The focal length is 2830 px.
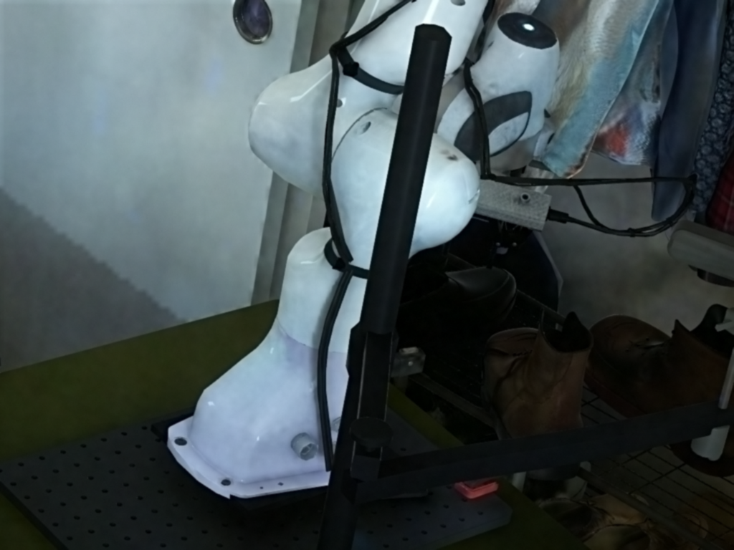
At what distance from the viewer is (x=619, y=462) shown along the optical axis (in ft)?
13.550

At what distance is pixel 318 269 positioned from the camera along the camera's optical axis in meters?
2.801

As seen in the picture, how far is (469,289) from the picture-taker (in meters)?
3.700

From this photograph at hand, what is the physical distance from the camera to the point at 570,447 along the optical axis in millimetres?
2376

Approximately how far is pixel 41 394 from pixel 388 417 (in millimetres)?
375

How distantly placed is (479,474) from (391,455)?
61.6 centimetres

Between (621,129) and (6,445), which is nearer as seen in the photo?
(6,445)

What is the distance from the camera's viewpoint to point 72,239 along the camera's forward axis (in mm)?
3719

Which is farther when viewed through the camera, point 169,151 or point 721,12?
point 169,151

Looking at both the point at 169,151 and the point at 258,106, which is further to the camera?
the point at 169,151

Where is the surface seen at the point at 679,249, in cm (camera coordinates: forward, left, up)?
(240.7, -26.5, 2.2)

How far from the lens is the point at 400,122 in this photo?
7.654 ft

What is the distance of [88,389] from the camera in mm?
3048

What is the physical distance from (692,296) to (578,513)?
0.399 metres

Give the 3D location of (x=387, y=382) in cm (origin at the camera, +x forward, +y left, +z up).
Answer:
(235.3, -1.7, -9.0)

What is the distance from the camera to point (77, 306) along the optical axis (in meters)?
3.751

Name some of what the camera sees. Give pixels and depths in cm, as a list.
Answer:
- brown boot (527, 400): 344.7 cm
- shoe rack (651, 513): 340.7 cm

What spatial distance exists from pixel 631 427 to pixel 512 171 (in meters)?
0.861
